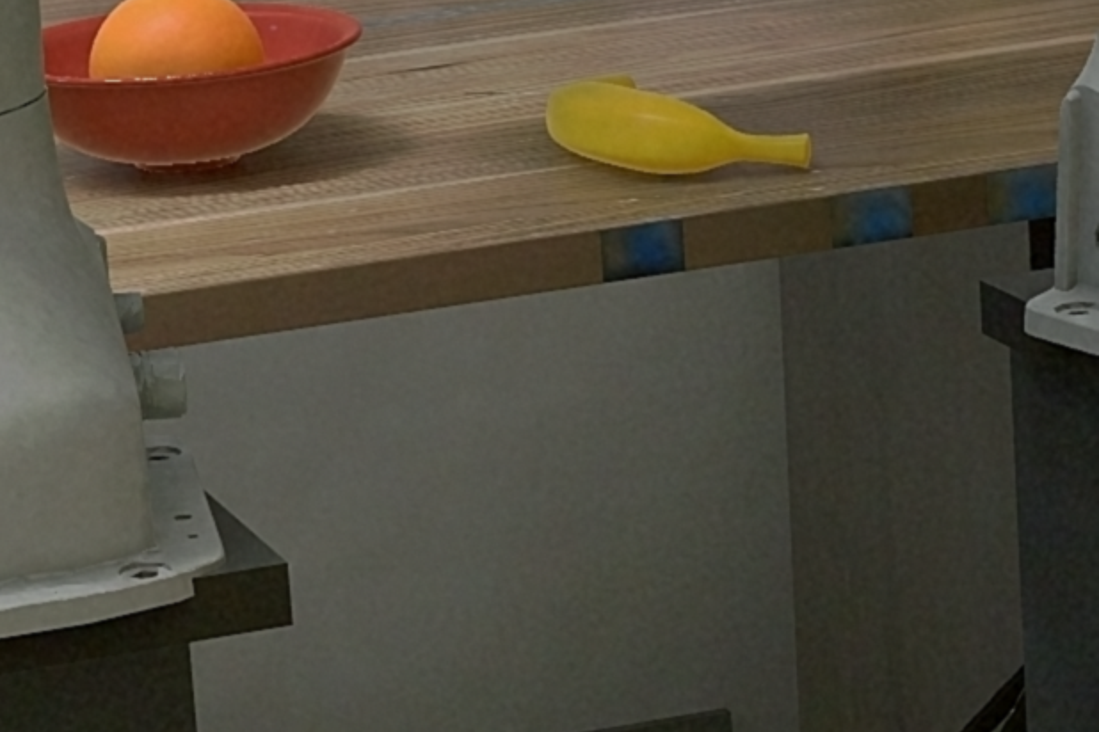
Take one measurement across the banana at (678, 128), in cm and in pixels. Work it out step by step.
Actual span: about 3.1 cm
Endpoints: (667, 174), (685, 103)
Apparent span = sqrt((685 - 667)^2 + (174 - 103)^2) = 73 px
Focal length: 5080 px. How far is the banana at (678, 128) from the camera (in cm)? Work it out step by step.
Distance from the camera = focal length * actual span / apparent span = 5080 * 3.1 / 73 = 215.7 cm
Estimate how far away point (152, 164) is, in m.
2.23
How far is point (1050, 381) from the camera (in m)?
1.86
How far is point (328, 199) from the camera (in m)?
2.17
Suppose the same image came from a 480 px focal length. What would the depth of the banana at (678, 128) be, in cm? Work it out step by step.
Distance from the camera = focal length * actual span / apparent span = 480 * 3.1 / 73 = 20.4 cm
